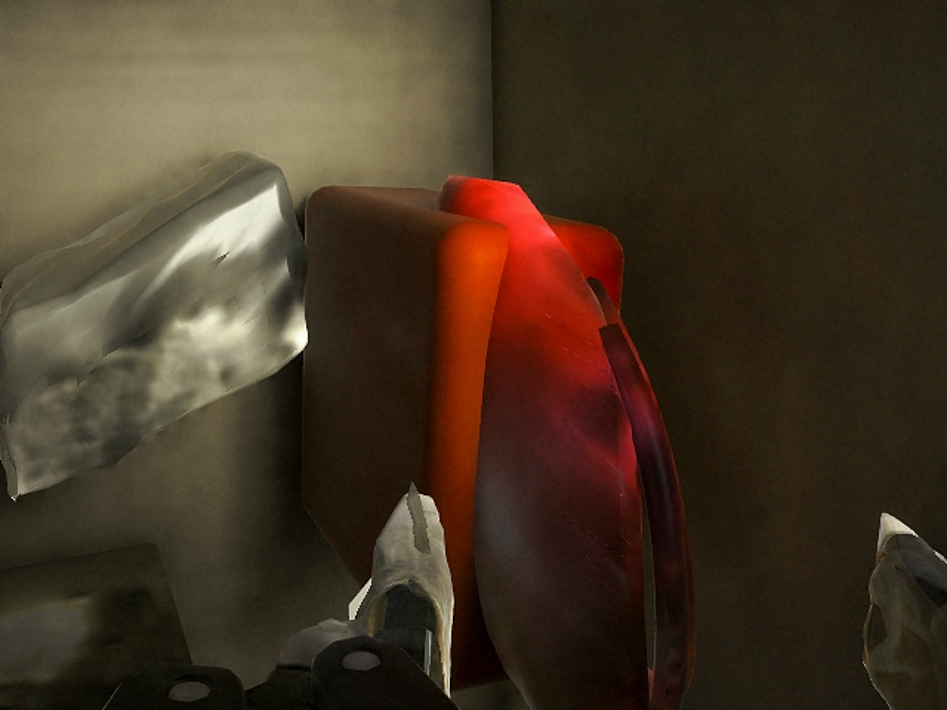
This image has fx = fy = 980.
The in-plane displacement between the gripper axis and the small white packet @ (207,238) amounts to 9.2 cm left and 5.0 cm up.
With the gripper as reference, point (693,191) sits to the right.
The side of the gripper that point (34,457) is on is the left.
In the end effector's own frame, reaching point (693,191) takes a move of 2.1 cm right, 6.0 cm up and 8.1 cm forward.
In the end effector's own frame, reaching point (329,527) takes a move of 7.4 cm left, 4.2 cm down and 11.9 cm forward.
